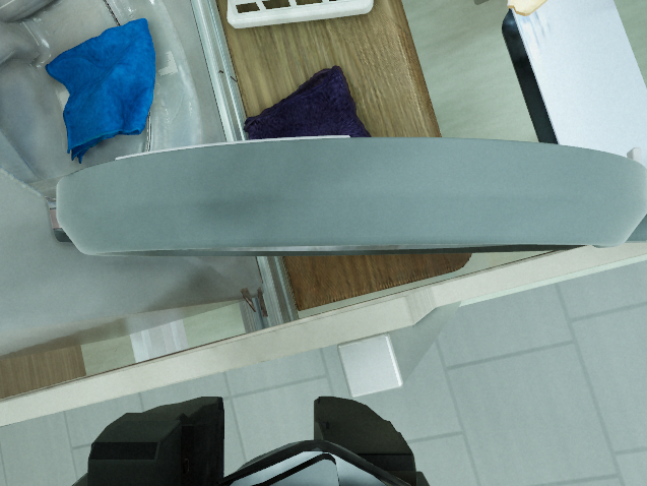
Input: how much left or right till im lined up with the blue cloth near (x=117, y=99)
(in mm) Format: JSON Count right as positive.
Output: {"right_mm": -141}
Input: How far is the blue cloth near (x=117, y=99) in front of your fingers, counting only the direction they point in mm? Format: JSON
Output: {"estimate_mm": 252}
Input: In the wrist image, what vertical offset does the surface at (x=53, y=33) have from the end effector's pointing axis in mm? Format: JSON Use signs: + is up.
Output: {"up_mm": 246}
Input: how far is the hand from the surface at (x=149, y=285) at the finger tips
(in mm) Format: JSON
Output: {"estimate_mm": 192}
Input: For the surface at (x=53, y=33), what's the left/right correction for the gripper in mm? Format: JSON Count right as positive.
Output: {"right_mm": -207}
